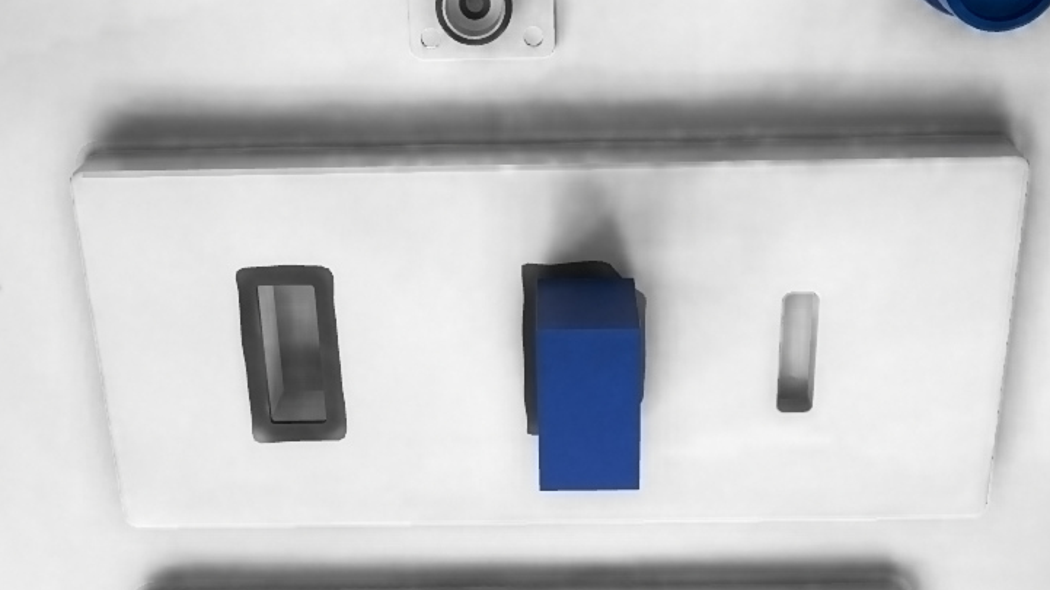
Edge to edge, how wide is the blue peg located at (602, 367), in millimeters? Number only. 12
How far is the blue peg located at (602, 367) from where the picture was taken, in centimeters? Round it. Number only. 16
